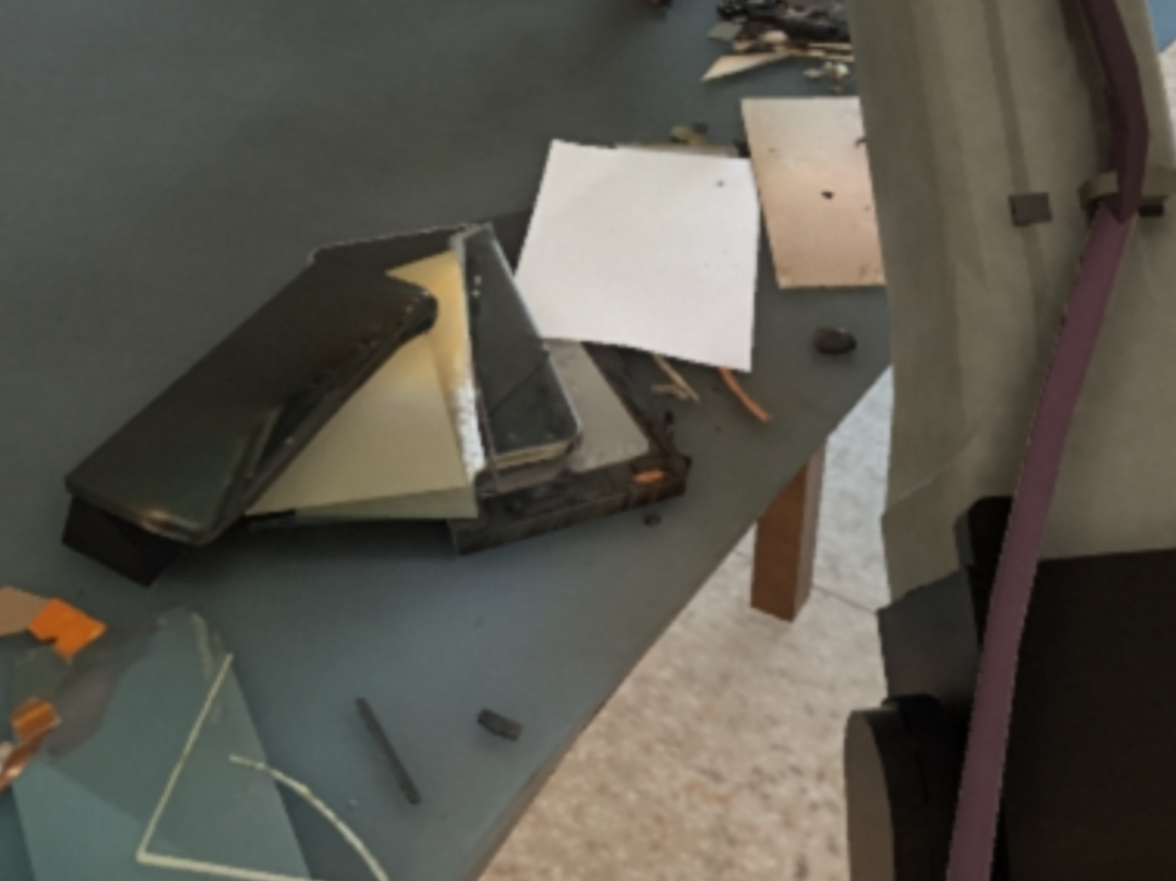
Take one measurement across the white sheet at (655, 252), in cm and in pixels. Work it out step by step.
Physical size ≈ 9.0 cm
Edges: (524, 244), (756, 259)
Size in pixels = √((756 − 524)² + (259 − 244)²) = 232 px
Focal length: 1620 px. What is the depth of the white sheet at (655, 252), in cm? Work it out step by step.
Depth = focal length × physical size ÷ size in pixels = 1620 × 9.0 ÷ 232 = 62.8 cm
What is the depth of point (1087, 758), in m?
0.25
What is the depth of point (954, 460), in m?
0.27
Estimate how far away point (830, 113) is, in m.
0.73
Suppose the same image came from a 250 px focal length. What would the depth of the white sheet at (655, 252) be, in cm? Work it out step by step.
Depth = focal length × physical size ÷ size in pixels = 250 × 9.0 ÷ 232 = 9.7 cm
